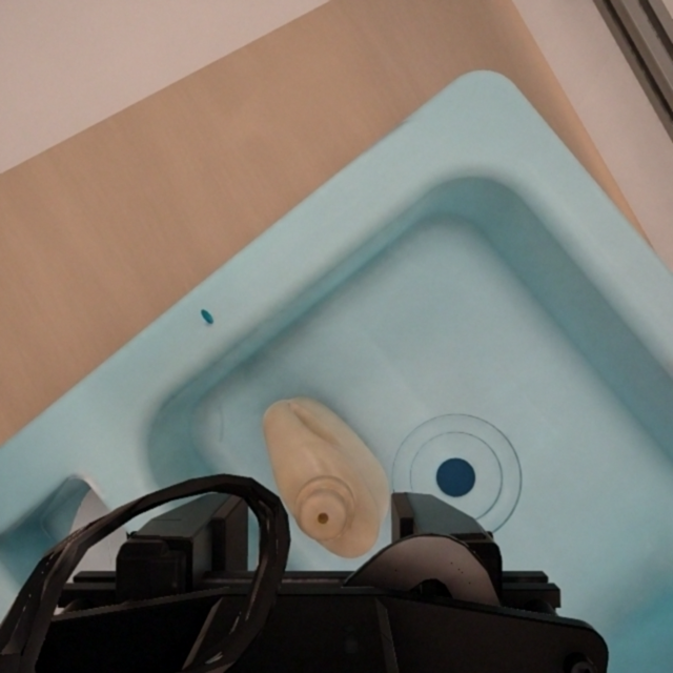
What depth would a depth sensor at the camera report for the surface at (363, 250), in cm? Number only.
21.2
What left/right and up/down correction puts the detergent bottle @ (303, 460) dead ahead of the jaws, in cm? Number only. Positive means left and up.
(+0.6, +1.6)
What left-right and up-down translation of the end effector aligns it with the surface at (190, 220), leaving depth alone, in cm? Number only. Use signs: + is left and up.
(+7.7, +12.5)
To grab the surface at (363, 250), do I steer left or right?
right
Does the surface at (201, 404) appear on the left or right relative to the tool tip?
left
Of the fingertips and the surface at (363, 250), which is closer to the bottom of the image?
the fingertips
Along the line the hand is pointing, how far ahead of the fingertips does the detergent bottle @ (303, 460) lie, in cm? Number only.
2.2
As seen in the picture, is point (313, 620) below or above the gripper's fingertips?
below
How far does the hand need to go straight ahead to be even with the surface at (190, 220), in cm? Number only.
15.0
